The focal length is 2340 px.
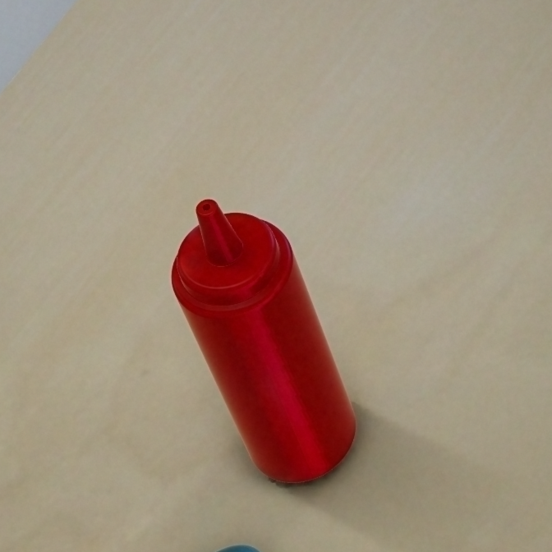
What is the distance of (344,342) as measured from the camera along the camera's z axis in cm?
71.9

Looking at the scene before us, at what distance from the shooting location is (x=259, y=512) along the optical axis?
0.694m

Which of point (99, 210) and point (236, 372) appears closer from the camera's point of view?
point (236, 372)

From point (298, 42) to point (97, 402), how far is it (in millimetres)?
146

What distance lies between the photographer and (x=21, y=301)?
2.505 feet

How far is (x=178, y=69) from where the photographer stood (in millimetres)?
800

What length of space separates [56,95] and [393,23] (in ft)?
0.392

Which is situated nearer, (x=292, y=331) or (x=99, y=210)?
(x=292, y=331)

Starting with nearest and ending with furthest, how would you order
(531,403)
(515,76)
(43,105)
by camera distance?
(531,403) → (515,76) → (43,105)

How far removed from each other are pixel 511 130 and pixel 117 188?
132 millimetres

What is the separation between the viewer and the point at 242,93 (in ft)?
2.578

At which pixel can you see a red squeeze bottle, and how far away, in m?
(254,360), 0.644 m

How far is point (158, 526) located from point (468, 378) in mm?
103

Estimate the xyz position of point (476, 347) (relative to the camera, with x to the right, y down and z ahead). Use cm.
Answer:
(6.0, 2.2, 70.5)

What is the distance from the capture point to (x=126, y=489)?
0.712m

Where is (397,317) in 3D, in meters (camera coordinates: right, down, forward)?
(0.037, 0.013, 0.719)

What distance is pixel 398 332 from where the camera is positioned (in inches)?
28.19

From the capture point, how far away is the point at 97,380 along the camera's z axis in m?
0.737
